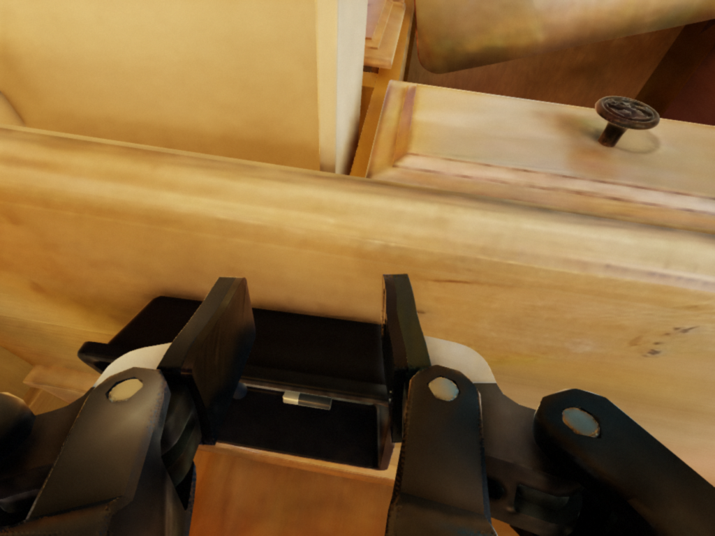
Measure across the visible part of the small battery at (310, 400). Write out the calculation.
Actual size: about 4.4 cm
Endpoints: (282, 396), (331, 403)
Size in the image = sqrt((331 - 282)^2 + (403 - 396)^2) = 49 px
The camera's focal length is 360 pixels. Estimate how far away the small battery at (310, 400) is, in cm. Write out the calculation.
Depth = focal length * actual size / size in the image = 360 * 4.4 / 49 = 32.3 cm
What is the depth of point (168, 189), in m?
0.160
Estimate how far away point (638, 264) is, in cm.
15.0
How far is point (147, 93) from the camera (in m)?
0.299
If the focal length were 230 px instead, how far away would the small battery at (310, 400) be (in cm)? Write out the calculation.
Depth = focal length * actual size / size in the image = 230 * 4.4 / 49 = 20.7 cm
